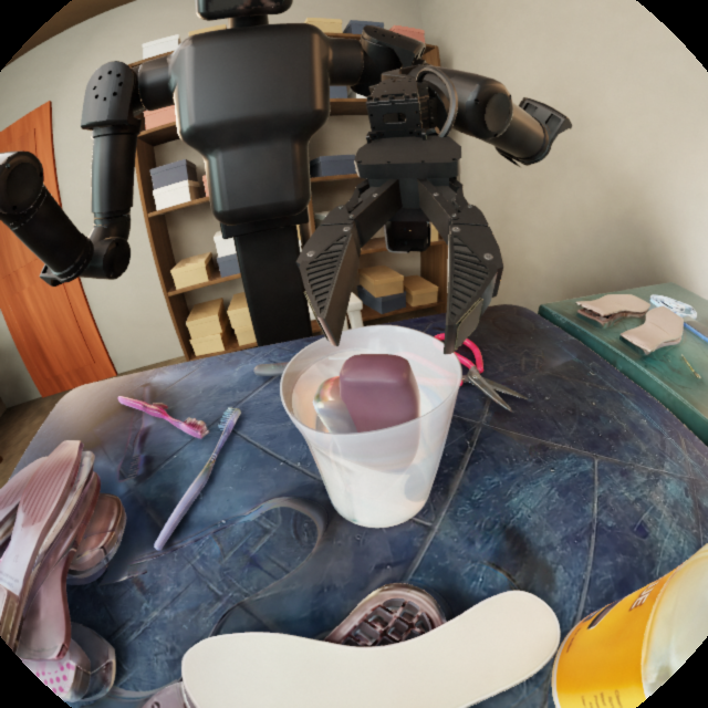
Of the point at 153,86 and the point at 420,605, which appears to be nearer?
the point at 420,605

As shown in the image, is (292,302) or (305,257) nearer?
(305,257)

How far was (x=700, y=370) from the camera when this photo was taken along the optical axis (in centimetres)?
29.3

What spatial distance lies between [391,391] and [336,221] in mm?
118

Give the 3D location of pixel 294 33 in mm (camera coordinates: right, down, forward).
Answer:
(-92, -495, 293)

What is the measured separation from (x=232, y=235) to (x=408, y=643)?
67.8 cm

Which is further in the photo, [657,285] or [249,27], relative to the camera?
[657,285]

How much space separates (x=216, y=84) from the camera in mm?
311

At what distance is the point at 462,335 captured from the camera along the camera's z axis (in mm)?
149

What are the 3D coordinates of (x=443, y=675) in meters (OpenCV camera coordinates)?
(0.049, 0.176, 0.101)

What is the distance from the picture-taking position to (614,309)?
457 mm

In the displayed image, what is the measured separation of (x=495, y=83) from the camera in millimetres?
210

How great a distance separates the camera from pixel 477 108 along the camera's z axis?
0.230 m

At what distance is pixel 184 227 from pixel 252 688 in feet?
6.636

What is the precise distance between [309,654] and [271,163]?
22.99 inches

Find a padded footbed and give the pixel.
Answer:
(669,323)

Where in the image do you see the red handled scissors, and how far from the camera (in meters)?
[482, 382], 0.335 meters

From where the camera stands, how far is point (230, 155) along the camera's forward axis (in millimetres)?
400

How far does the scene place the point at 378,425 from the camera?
15.4 centimetres
